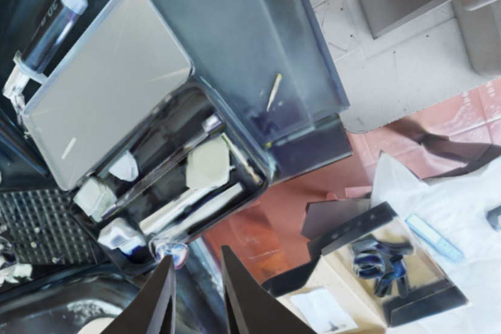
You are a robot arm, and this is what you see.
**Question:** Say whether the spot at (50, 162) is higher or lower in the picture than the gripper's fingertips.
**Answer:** higher

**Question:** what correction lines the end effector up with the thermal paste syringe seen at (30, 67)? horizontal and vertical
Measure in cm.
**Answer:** 13.5 left, 5.6 up

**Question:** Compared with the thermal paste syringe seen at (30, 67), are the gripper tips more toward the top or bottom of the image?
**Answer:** bottom

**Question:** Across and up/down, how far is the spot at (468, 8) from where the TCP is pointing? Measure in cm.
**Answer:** 29.1 right, 10.4 up

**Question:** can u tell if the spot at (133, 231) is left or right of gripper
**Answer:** left

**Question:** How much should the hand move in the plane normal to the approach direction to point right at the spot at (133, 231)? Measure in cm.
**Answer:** 5.6 left, 6.7 down

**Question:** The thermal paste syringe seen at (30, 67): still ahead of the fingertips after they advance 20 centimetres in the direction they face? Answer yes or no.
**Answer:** no

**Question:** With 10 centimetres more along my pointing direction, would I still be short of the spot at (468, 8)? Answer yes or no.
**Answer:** yes

